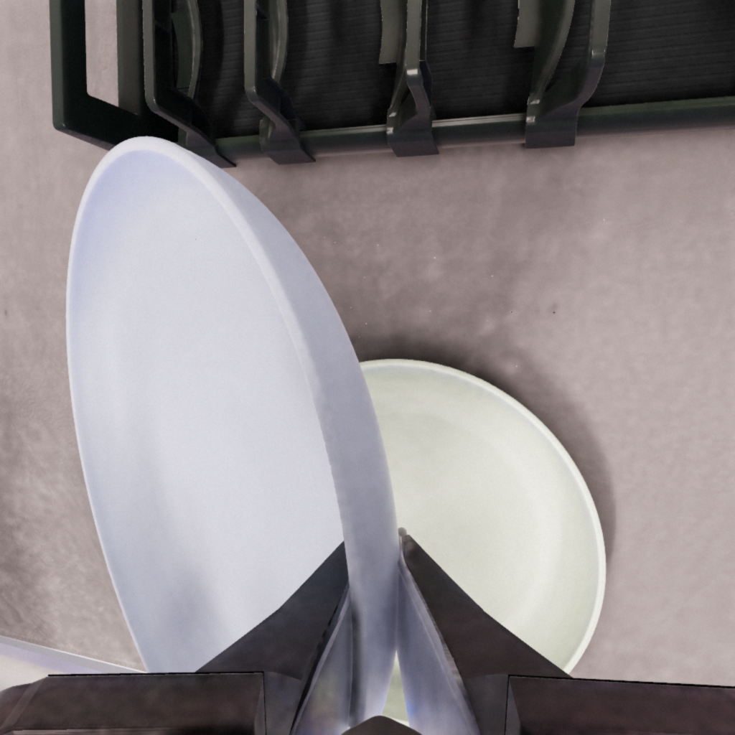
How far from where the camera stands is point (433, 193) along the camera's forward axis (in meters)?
0.282

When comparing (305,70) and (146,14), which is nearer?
(146,14)

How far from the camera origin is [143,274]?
209mm

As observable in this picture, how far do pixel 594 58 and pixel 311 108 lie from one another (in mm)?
151

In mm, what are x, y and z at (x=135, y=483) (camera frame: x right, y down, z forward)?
(-105, 52, 245)

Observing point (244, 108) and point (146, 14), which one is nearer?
point (146, 14)

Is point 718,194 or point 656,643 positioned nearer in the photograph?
point 718,194

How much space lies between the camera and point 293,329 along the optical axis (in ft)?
0.316

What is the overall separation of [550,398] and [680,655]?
0.142 m

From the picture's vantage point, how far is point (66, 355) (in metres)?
0.365

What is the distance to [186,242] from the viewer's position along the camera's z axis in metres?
0.182

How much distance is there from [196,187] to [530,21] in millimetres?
186

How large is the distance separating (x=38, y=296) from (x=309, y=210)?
0.671ft

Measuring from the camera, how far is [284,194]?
1.005 ft

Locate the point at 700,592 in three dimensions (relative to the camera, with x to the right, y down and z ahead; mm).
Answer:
(162, 109, 264)

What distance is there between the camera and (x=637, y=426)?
264mm

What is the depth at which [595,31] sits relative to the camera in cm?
18.4

